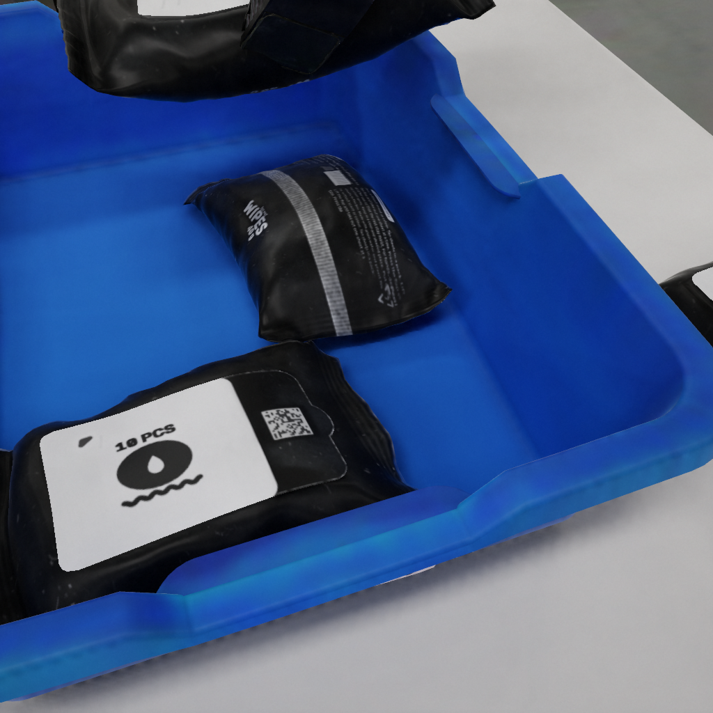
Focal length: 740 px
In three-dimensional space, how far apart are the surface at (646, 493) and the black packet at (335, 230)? That's roughly 15.6 centimetres.
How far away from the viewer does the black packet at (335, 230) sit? It's roughly 30.4 centimetres from the lens.
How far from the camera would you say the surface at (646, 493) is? Estimated at 26.6 centimetres.
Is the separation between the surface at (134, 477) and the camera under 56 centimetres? Yes.
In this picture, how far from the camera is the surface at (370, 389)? I'd say 29.3 centimetres.
